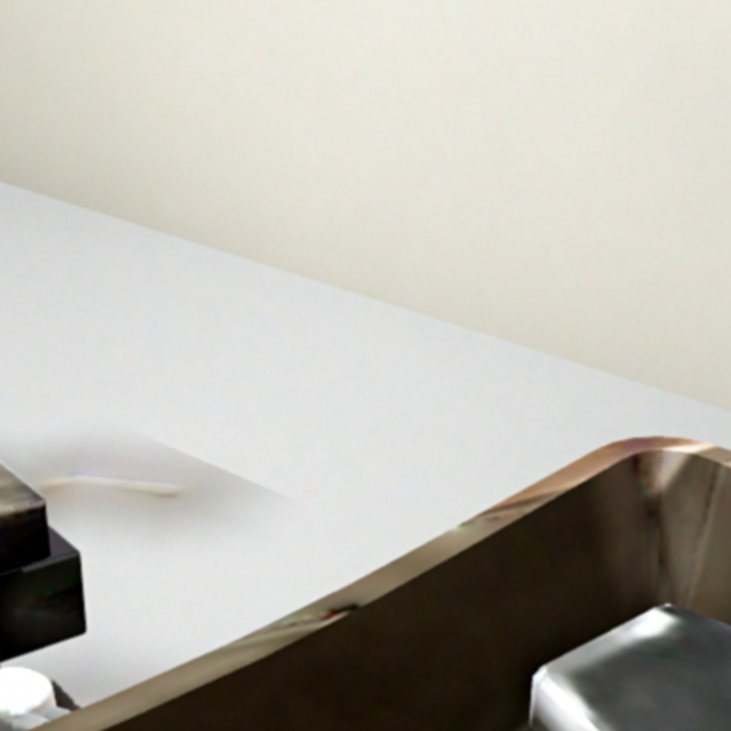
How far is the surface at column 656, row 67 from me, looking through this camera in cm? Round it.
77cm

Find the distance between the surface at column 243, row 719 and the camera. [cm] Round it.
36cm

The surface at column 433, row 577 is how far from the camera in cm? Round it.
40cm

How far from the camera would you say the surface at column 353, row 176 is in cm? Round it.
96cm

